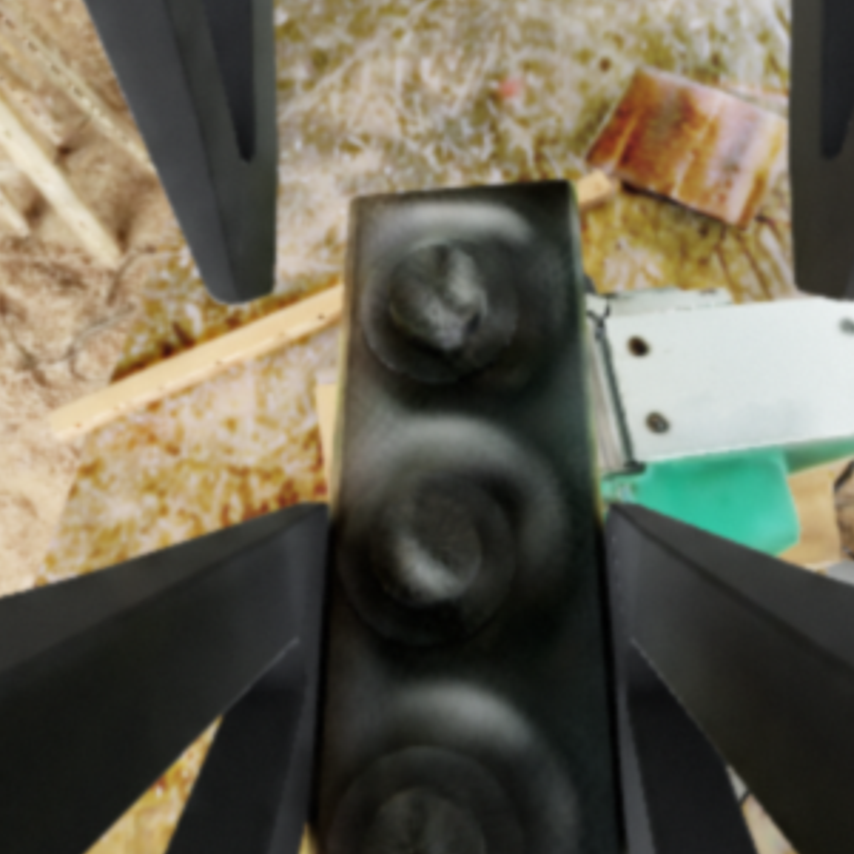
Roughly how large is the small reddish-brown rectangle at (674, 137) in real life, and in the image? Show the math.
Real size ≈ 13.5 cm
Edge pixels: (611, 108), (774, 182)
Apparent size = √((774 - 611)² + (182 - 108)²) = 179 px
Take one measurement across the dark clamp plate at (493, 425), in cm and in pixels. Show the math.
Real size ≈ 2.7 cm
Edge pixels: (324, 576), (608, 576)
Apparent size = 608 - 324 = 284 px
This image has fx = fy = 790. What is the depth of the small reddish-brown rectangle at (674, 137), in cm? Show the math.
Depth = focal length × real size / apparent size = 790 × 13.5 / 179 = 59.6 cm
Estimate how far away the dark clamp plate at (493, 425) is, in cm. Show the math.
Depth = focal length × real size / apparent size = 790 × 2.7 / 284 = 7.5 cm
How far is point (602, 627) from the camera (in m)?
0.072
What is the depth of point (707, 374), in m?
0.380
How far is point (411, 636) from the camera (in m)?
0.071
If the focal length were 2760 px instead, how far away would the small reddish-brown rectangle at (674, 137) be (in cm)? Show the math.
Depth = focal length × real size / apparent size = 2760 × 13.5 / 179 = 208.2 cm
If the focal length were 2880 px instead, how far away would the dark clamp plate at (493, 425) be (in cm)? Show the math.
Depth = focal length × real size / apparent size = 2880 × 2.7 / 284 = 27.4 cm
